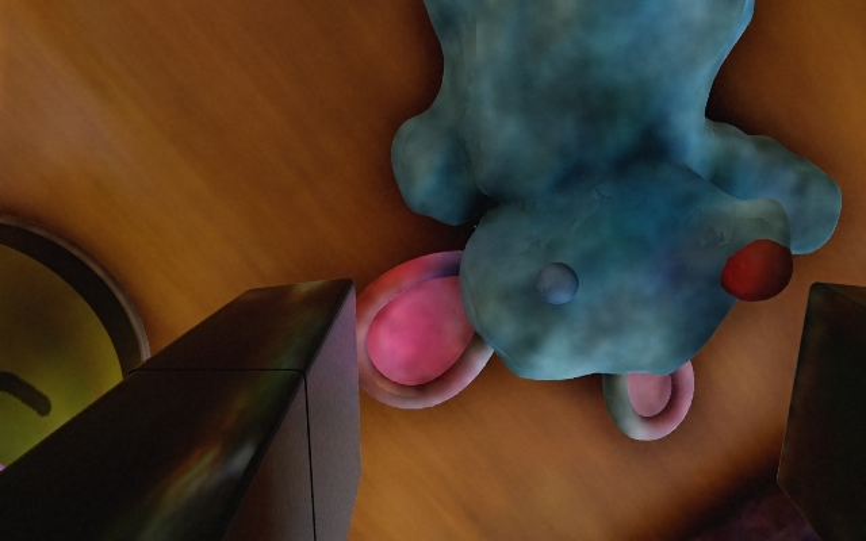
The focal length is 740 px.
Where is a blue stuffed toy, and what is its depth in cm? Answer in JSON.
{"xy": [606, 211], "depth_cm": 7.8}
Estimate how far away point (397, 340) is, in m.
0.099
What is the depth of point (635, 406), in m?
0.104
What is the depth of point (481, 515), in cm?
11.9
